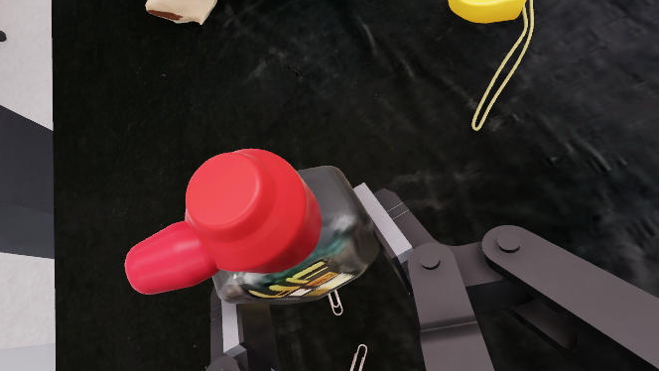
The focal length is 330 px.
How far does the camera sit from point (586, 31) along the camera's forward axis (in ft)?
0.973

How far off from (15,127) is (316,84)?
1.406ft

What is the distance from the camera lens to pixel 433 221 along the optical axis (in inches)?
10.60

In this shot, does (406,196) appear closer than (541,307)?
No

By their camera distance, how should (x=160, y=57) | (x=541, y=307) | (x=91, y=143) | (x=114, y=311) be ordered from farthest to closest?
(x=160, y=57) → (x=91, y=143) → (x=114, y=311) → (x=541, y=307)

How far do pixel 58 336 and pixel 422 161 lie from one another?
36.4cm

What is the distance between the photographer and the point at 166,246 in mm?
66

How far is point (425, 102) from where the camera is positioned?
0.998ft

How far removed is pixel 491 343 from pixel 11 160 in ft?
1.878

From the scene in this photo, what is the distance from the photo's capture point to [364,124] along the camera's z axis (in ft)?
1.013

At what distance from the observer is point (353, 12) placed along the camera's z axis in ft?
1.165

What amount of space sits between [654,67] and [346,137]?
0.254 meters

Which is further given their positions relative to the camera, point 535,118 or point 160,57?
point 160,57

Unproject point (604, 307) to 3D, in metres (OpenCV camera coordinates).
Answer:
(0.053, 0.023, 0.067)

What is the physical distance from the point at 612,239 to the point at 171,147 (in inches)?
15.32

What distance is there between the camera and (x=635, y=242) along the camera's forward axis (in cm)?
23.9

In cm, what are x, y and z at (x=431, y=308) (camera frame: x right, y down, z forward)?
(2.4, 2.8, 8.0)

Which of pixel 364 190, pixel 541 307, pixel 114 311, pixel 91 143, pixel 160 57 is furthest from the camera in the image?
pixel 160 57

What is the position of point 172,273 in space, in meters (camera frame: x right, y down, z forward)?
(-0.031, 0.017, 0.065)

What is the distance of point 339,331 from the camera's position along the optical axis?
256 mm

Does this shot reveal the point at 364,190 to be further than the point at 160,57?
No

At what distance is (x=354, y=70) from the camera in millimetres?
330

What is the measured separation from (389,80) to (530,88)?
120 mm
